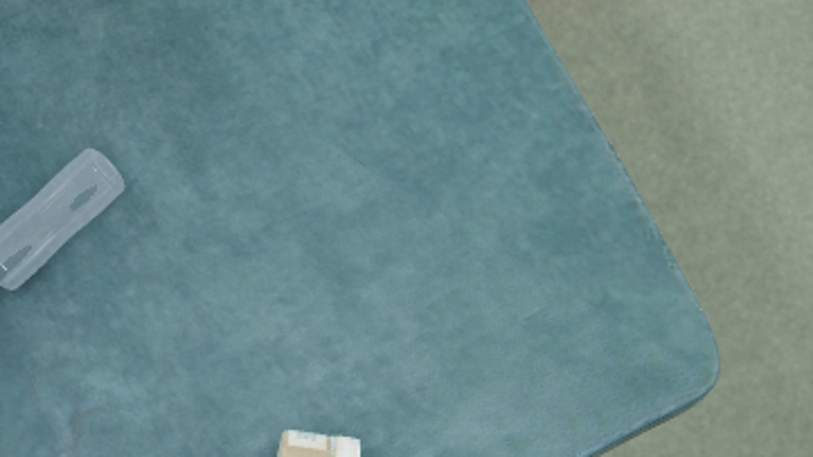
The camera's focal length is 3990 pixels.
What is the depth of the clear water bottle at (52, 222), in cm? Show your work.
Physical span ≈ 4.9 cm
Opposite edges: (31, 199), (67, 238)
Span in pixels = √((67 - 31)² + (238 - 199)²) = 53 px
Depth = focal length · physical span / span in pixels = 3990 · 4.9 / 53 = 368.9 cm
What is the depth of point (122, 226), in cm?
375.5
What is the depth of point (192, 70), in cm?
381.0
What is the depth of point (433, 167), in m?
3.80
